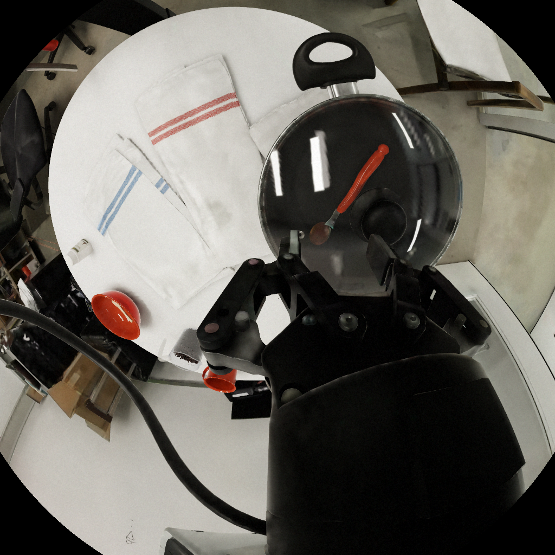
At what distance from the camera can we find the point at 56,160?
0.917 feet

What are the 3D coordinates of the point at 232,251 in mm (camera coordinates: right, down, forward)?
(-79, -46, 385)

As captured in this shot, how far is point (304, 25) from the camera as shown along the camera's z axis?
0.167 meters

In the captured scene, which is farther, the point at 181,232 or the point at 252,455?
the point at 252,455

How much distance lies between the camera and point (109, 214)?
0.354 m

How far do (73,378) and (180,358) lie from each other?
2.939 feet

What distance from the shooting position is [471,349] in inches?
3.00

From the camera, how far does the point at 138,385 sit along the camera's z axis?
113.2 cm

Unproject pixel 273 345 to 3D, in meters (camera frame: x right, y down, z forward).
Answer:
(-0.001, 0.024, 0.077)

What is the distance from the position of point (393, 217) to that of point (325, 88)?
144 mm

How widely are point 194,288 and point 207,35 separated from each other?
0.462 m

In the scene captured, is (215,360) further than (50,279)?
No

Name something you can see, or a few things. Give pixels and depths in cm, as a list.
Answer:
- clear cup (191, 340): 49.7 cm
- black pot (329, 79): 14.9 cm
- white towel (195, 126): 26.4 cm
- desk chair (35, 206): 65.0 cm

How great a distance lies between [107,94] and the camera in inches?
8.60

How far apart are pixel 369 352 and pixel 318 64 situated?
227 millimetres

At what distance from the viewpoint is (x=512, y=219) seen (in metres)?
0.875

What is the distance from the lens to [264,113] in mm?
257

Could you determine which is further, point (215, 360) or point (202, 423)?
point (202, 423)
